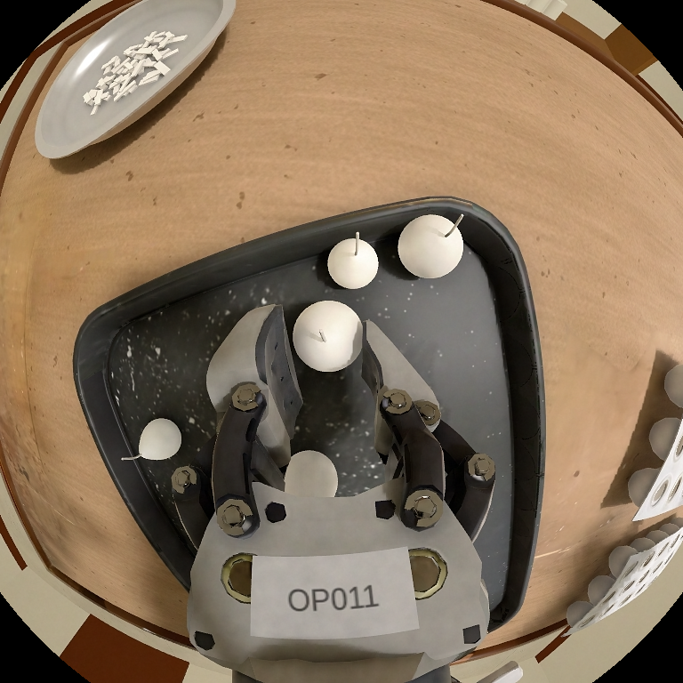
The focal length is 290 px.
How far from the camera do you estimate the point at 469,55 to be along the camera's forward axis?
0.446 ft

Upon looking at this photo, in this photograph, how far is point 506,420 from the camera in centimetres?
16.3

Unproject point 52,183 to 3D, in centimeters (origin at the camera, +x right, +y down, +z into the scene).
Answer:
(-26.2, -14.3, 14.2)

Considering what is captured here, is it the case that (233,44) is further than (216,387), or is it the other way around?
(233,44)

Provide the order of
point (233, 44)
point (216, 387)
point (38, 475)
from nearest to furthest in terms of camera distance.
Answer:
point (216, 387) < point (233, 44) < point (38, 475)

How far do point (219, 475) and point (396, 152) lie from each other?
18.0 centimetres

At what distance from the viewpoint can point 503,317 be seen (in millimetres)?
154

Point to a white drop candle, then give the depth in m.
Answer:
(165, 436), 0.141 m

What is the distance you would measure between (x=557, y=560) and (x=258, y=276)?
0.39 meters

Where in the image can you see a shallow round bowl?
[120,117]

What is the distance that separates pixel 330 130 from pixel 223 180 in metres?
0.07

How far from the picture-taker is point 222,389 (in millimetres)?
83

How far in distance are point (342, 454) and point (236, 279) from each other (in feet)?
0.39

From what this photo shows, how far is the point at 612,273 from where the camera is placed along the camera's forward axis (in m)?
0.16

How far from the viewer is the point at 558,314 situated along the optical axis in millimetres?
159

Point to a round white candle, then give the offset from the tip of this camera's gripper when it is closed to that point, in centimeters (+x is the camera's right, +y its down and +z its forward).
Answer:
(335,325), offset (0.4, 0.1, -1.8)

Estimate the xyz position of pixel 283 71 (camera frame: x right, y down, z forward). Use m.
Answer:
(-0.041, -0.188, 0.139)

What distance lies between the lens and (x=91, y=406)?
142mm

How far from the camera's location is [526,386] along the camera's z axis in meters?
0.15

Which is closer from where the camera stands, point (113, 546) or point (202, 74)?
point (202, 74)
